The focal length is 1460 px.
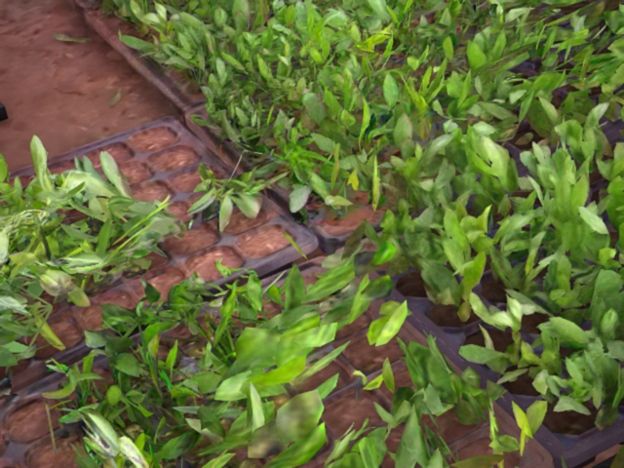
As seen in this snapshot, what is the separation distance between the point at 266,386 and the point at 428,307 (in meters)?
0.18

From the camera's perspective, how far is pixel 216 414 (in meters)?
0.86

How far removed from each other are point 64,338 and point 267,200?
201 millimetres

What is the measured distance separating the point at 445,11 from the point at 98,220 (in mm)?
358

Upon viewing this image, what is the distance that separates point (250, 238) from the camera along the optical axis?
1.09 metres

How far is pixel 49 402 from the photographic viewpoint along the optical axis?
98.1cm

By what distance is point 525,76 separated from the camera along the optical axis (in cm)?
125.6

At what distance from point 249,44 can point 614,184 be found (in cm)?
38.9

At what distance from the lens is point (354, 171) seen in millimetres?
1044

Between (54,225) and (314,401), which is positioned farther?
(54,225)

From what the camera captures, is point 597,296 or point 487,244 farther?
point 487,244

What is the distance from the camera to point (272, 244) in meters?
1.08

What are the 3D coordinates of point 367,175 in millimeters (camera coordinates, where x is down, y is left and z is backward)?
(-42, -40, -1063)

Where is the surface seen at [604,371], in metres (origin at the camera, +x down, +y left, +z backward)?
(0.082, -0.174, -0.870)

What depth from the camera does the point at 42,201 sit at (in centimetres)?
106.6

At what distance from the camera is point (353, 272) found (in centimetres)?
96.9

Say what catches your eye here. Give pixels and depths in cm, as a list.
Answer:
- green leafy cutting (14, 331): 98.2 cm
- green plant cutting (251, 198): 112.1 cm

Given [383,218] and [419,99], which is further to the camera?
[419,99]
